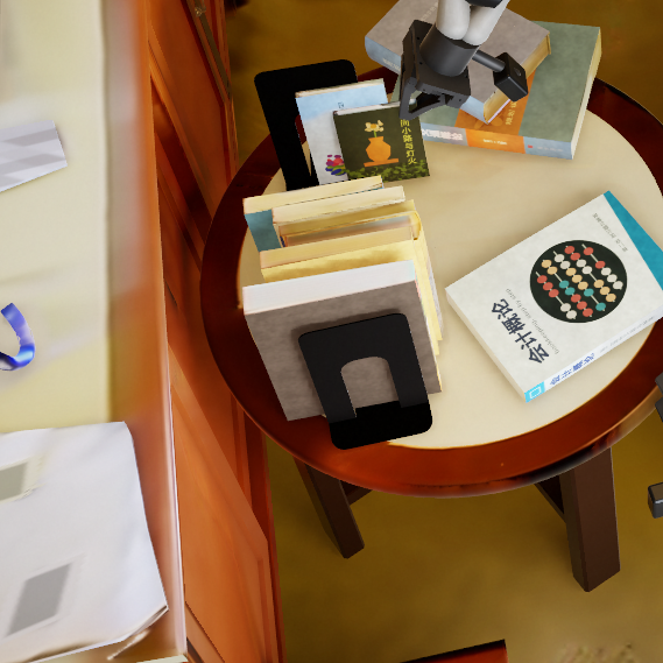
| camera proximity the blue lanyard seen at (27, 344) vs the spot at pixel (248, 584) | blue lanyard seen at (27, 344) |
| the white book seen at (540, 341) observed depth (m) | 2.00 |
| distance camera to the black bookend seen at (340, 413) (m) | 2.01 |
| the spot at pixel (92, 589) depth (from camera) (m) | 1.63 |
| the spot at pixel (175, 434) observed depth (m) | 1.86 |
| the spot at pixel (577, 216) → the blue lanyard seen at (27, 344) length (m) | 0.68 |
